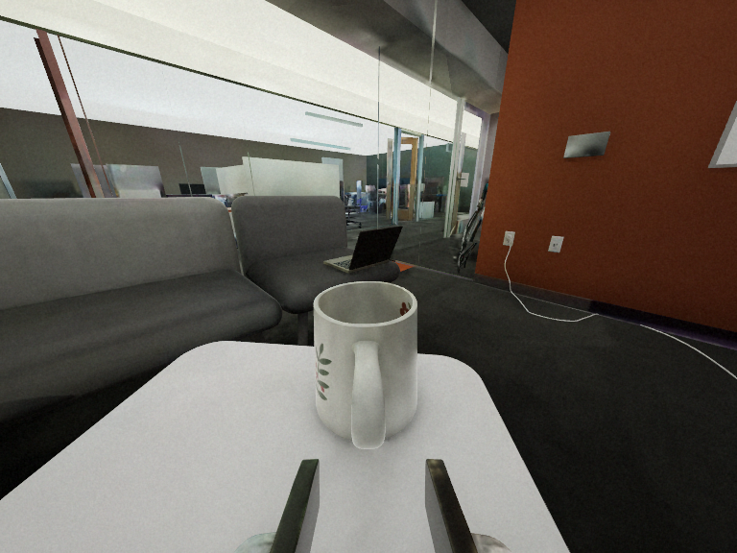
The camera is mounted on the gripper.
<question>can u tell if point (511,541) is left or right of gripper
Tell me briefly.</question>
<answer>Right!</answer>
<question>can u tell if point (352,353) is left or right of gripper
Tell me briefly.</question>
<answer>Left!</answer>
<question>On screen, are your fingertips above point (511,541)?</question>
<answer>Yes.</answer>
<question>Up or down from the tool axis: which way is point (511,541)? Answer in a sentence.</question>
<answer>To aim directly at point (511,541), the end effector must shift, in its own frame, down.</answer>
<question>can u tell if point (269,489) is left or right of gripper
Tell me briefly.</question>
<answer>Left!</answer>
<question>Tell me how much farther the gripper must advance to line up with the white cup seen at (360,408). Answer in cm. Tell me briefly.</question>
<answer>3.0 cm or so.</answer>
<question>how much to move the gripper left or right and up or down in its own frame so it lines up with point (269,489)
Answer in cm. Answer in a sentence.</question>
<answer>Aligning the claw with point (269,489) in the gripper's own frame takes 6.9 cm to the left and 6.4 cm down.</answer>
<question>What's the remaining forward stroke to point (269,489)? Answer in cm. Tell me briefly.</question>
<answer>Point (269,489): 5.7 cm.</answer>
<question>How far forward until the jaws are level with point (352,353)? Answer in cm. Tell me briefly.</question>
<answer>Around 7.1 cm to go.</answer>
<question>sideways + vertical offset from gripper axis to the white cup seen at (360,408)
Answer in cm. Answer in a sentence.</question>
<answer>Jog 0.6 cm to the left and 1.1 cm up.</answer>
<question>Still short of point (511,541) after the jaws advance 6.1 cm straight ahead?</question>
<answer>No.</answer>
